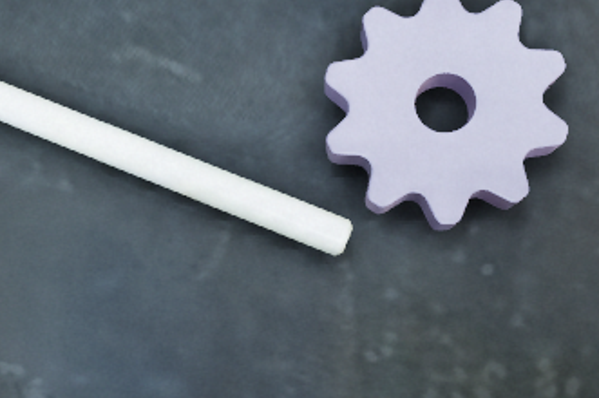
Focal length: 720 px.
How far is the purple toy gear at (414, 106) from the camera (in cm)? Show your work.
Actual size: about 4.4 cm
Edge pixels: (342, 109), (544, 103)
Apparent size = sqrt((544 - 342)^2 + (109 - 103)^2) = 202 px
Depth = focal length * actual size / apparent size = 720 * 4.4 / 202 = 15.7 cm
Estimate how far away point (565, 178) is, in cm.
16.3
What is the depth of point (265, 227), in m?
0.164
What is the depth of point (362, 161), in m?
0.163
